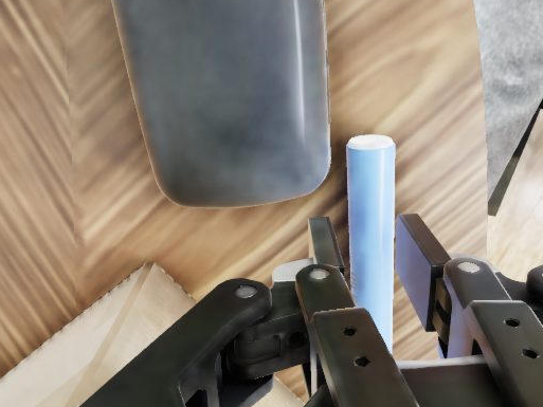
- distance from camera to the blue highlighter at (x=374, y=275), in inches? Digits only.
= 7.7
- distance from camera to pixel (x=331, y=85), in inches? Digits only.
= 7.4
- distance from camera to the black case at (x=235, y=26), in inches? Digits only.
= 5.8
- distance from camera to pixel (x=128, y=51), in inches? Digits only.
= 6.1
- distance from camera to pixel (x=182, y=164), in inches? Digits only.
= 6.4
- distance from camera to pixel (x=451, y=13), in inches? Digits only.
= 7.0
